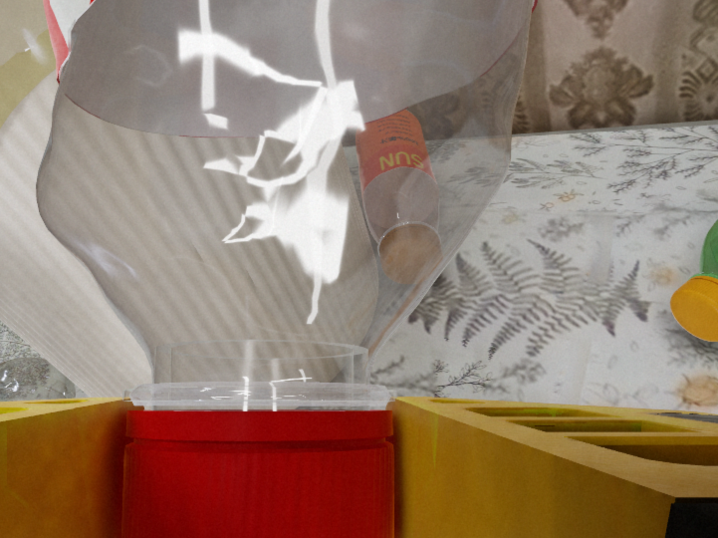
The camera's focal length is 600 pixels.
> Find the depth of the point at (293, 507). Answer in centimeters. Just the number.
6.0
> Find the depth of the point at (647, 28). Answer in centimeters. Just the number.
43.9
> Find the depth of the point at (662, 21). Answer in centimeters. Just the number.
43.3
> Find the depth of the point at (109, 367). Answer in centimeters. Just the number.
30.2
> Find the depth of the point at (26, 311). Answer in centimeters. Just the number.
27.4
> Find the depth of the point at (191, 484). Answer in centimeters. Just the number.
6.0
